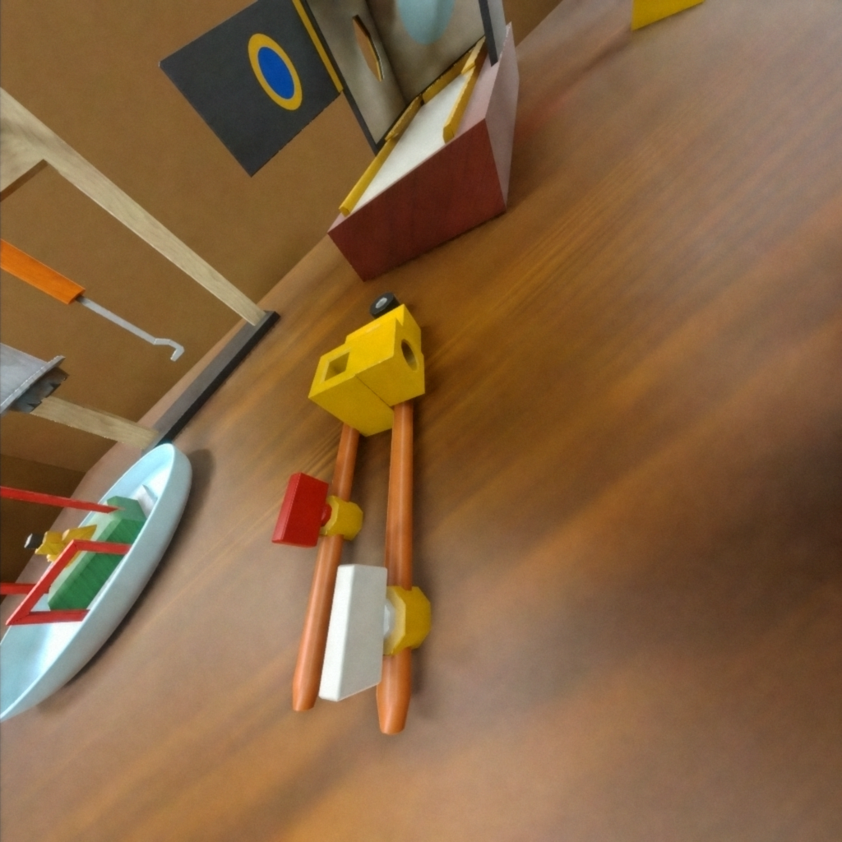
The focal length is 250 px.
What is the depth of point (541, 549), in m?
0.072
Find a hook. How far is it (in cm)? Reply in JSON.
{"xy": [60, 287], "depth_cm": 21.9}
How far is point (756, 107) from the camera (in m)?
0.114
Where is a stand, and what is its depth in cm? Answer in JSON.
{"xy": [20, 131], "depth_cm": 21.3}
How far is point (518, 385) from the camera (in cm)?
10.3
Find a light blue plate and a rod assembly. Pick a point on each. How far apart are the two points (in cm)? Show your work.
Light blue plate: at (44, 652), depth ≈ 19.2 cm
Rod assembly: at (368, 375), depth ≈ 9.8 cm
Gap across the image ≈ 33.0 cm
Depth gap = 19.2 - 9.8 = 9.4 cm
Distance = √(gap across the image² + depth gap²) = √(33.0² + 9.4²) = 34.3 cm
